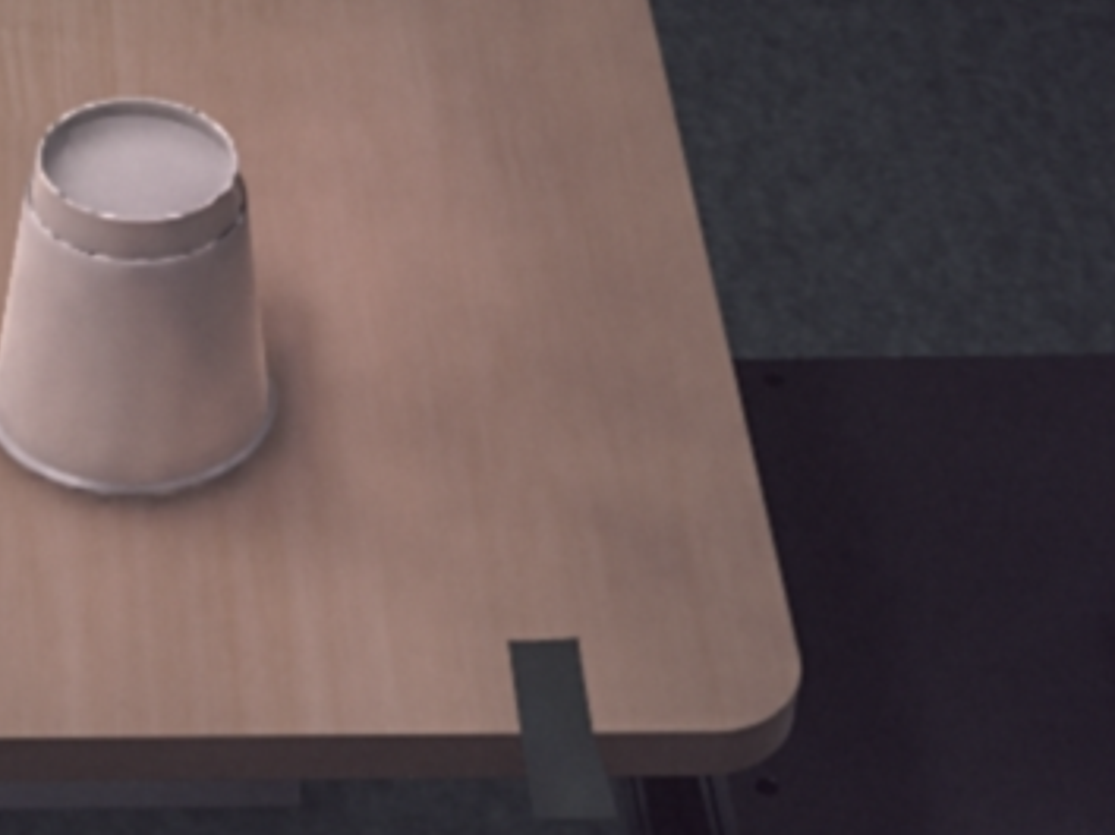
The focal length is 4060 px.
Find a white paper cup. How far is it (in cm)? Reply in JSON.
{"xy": [130, 379], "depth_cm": 117.8}
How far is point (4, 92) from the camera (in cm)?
135.3
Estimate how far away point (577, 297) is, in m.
1.281
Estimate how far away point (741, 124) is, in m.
2.629
